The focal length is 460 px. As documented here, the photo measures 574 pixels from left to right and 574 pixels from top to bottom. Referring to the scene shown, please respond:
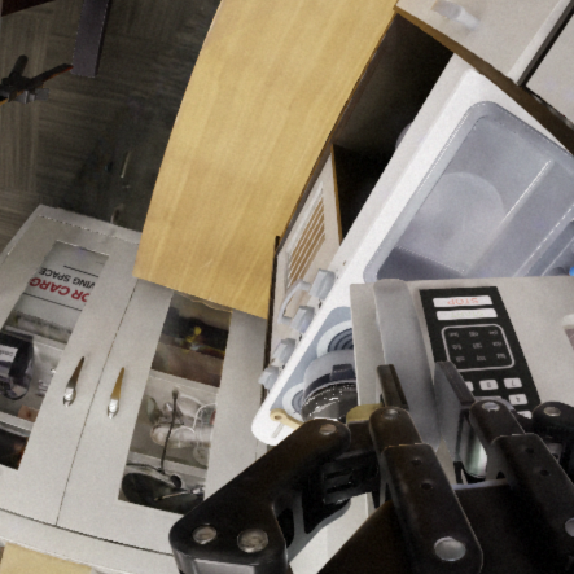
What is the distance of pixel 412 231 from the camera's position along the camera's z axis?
565 mm

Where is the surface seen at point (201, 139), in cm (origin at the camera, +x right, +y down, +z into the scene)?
(-18.8, -32.4, 96.2)

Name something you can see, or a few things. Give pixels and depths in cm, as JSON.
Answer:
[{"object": "tan rectangular panel", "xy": [22, 572], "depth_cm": 69.1}, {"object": "cabinet door", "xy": [71, 305], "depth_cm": 121.6}]

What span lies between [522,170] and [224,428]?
0.914 metres

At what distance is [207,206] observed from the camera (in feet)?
3.523

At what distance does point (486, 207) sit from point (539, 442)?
500 millimetres

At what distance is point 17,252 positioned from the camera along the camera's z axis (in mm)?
1270

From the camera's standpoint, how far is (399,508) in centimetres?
7.9

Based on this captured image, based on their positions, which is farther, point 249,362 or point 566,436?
point 249,362

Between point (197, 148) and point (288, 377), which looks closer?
point (288, 377)

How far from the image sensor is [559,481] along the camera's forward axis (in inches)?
3.03

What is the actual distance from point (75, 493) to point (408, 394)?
0.944 m

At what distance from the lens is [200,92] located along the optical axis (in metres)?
0.892

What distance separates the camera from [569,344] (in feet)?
0.676

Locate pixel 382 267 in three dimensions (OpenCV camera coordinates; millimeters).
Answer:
(115, -24, 544)

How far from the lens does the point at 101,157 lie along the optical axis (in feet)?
4.449

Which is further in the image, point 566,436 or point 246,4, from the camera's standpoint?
point 246,4

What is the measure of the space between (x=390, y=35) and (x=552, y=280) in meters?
0.651
